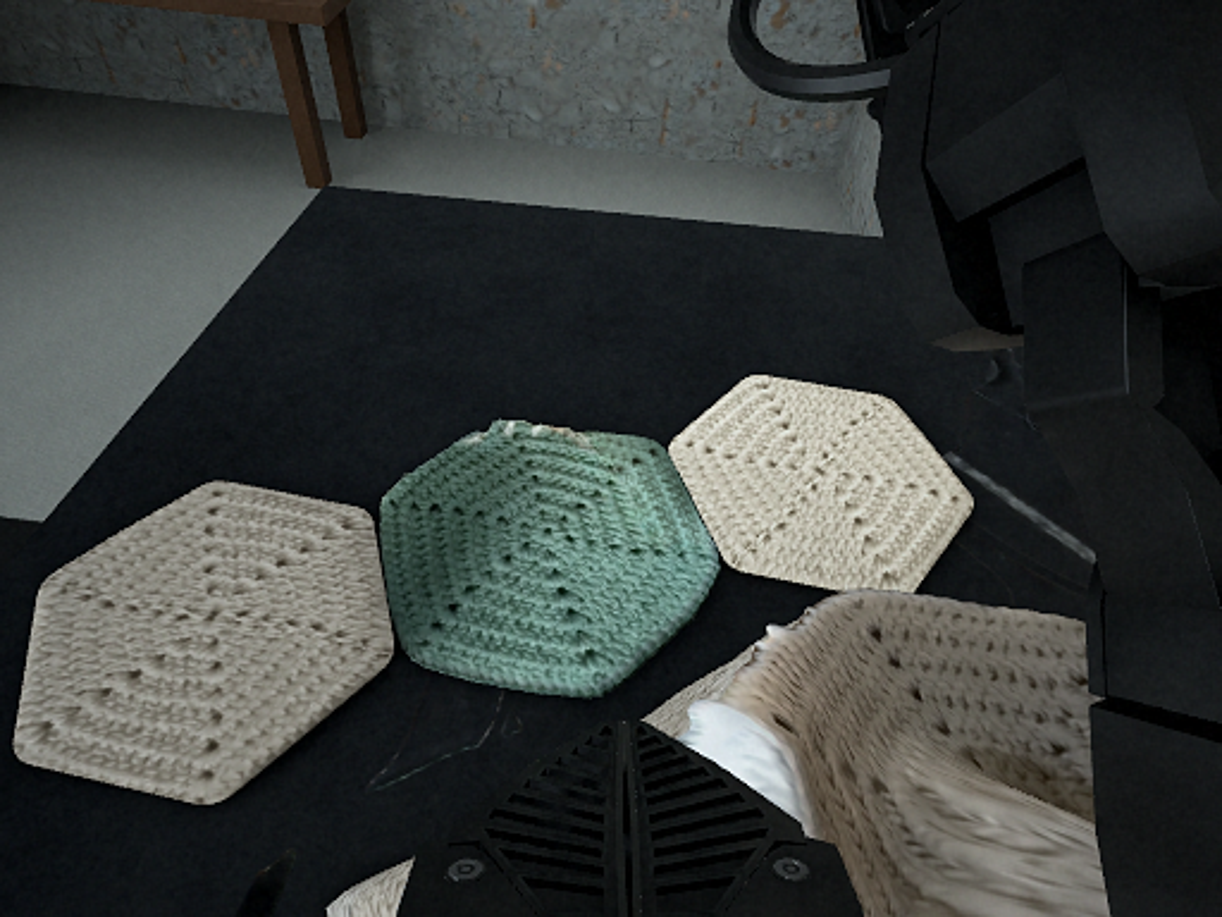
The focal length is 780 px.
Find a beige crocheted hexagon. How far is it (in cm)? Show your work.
Pixel: (125, 643)
Edges: (36, 607), (376, 675)
Span in pixels = √((376 - 36)² + (675 - 607)²) = 347 px
Physical span ≈ 16.1 cm
Distance = focal length × physical span / span in pixels = 780 × 16.1 / 347 = 36.2 cm
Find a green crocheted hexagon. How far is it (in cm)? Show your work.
Pixel: (545, 548)
Edges: (379, 536), (715, 582)
Span in pixels = √((715 - 379)² + (582 - 536)²) = 339 px
Physical span ≈ 16.9 cm
Distance = focal length × physical span / span in pixels = 780 × 16.9 / 339 = 38.9 cm
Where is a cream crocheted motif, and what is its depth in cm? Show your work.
Pixel: (826, 500)
Edges: (673, 459), (971, 513)
Span in pixels = √((971 - 673)² + (513 - 459)²) = 303 px
Physical span ≈ 16.5 cm
Distance = focal length × physical span / span in pixels = 780 × 16.5 / 303 = 42.5 cm
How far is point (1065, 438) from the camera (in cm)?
11.7
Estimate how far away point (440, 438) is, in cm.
44.6
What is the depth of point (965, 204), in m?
0.121
